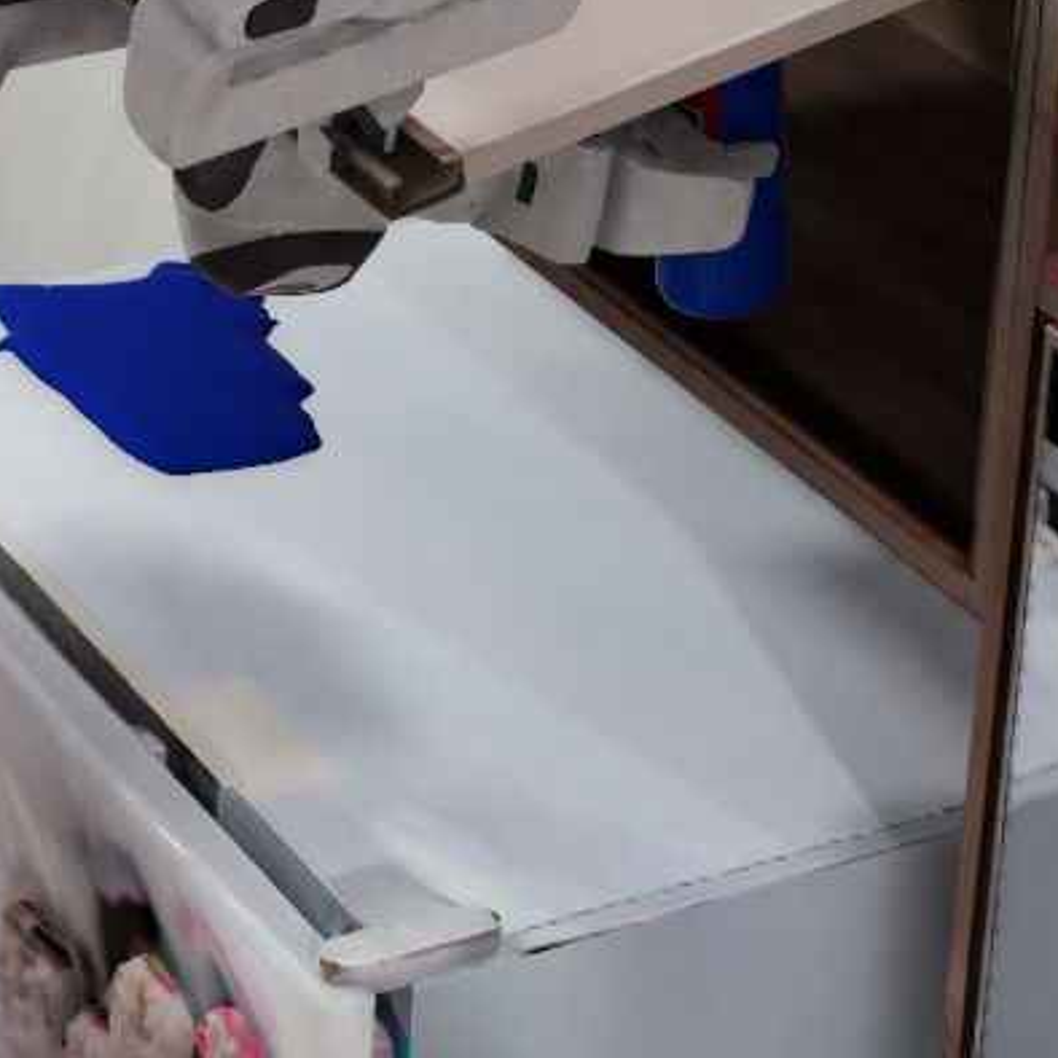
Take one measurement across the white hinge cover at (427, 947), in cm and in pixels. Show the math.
Real size ≈ 9.3 cm
Endpoints: (317, 972), (502, 931)
Size in the image = √((502 - 317)² + (972 - 931)²) = 189 px
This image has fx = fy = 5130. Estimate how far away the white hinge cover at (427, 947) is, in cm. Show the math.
Distance = focal length × real size / size in the image = 5130 × 9.3 / 189 = 252.4 cm
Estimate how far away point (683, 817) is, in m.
2.538
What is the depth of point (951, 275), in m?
2.660
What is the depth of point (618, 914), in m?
2.462
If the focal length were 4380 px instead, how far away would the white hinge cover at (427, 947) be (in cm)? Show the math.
Distance = focal length × real size / size in the image = 4380 × 9.3 / 189 = 215.5 cm
